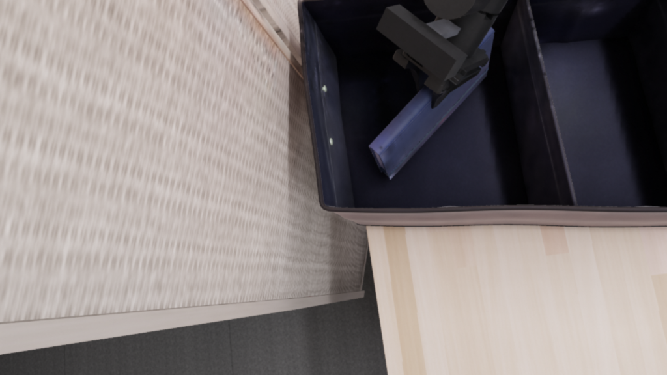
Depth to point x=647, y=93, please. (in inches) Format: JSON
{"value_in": 30.3}
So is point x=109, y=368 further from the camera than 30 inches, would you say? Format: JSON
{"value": true}
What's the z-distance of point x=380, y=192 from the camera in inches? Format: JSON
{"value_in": 33.3}
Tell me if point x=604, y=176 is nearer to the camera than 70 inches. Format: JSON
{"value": true}
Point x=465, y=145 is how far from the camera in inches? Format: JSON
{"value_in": 32.6}
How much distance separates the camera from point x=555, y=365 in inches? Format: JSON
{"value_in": 30.1}
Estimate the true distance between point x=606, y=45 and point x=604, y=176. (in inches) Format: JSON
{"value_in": 7.8}
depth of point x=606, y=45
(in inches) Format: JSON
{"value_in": 31.6}
